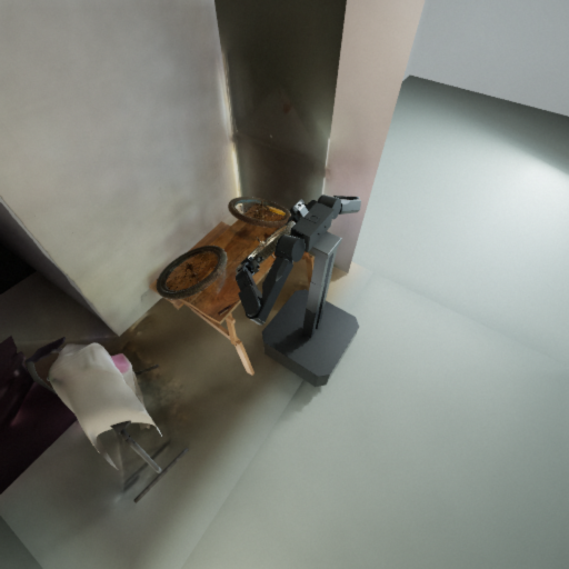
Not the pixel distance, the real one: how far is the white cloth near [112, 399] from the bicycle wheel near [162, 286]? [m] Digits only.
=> 0.73
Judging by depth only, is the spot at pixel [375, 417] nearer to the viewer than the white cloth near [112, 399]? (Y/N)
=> N
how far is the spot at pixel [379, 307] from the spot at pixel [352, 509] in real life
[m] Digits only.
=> 1.59
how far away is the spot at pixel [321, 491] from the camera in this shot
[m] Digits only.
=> 2.06
